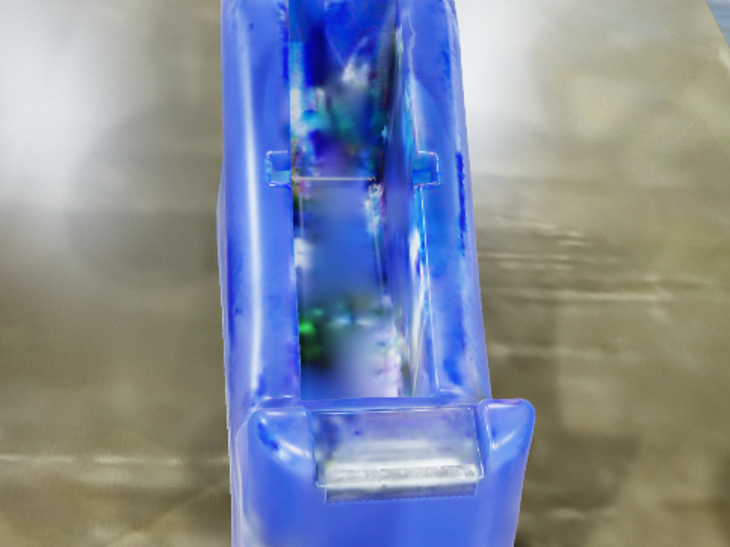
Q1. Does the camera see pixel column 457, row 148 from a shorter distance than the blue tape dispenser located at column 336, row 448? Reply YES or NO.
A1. NO

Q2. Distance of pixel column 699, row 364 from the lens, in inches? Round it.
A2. around 11 inches

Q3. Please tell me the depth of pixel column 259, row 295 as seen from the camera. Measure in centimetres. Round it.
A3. around 19 centimetres

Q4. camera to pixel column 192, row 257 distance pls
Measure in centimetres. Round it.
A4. around 30 centimetres

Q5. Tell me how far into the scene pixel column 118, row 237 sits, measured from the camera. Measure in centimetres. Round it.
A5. around 31 centimetres

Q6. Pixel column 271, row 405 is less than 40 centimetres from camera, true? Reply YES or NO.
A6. YES

